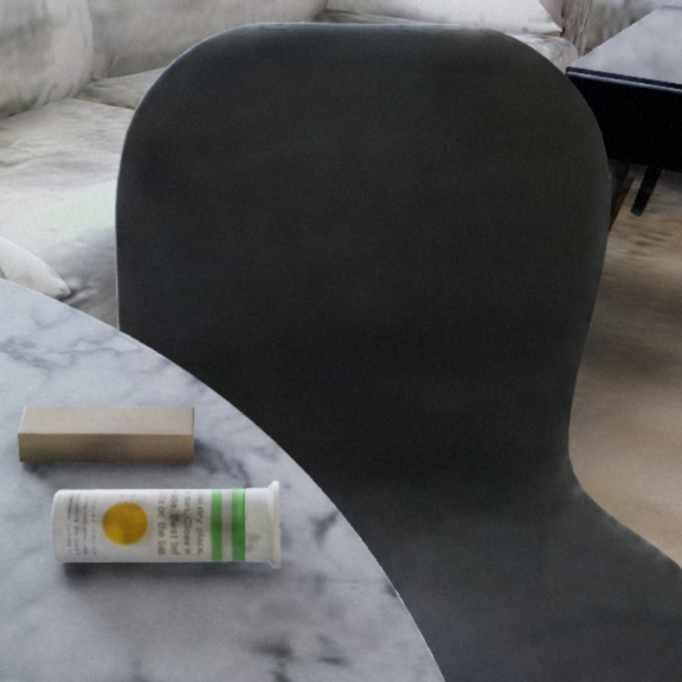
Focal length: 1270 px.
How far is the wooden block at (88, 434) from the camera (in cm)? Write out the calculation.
Real span ≈ 7.6 cm
Edges: (17, 434), (194, 434)
Apparent span = 194 - 17 = 177 px
Distance = focal length · real span / apparent span = 1270 · 7.6 / 177 = 54.5 cm
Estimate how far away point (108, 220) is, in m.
1.798
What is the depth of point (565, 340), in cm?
112.9
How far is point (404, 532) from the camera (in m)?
1.043
